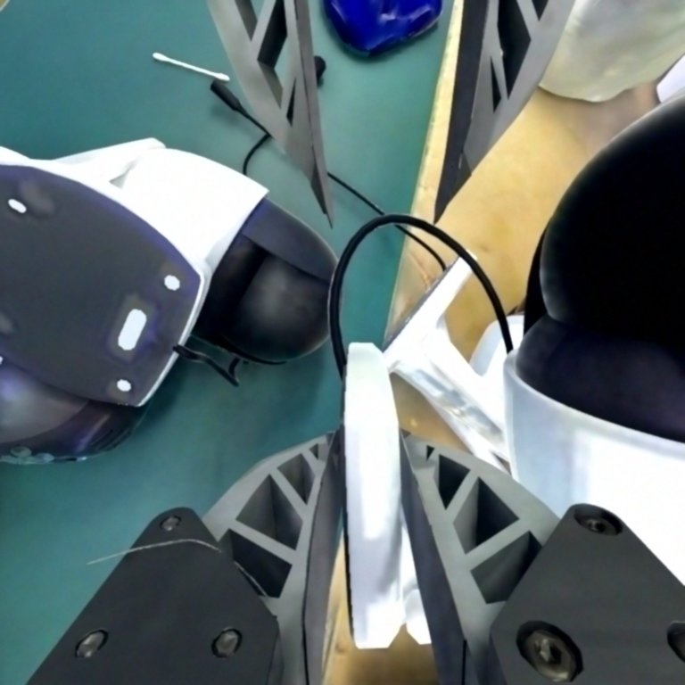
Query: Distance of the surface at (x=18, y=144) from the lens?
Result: Depth: 280 mm.
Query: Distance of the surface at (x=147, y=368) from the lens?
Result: Depth: 154 mm.
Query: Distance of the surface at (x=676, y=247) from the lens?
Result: Depth: 80 mm.
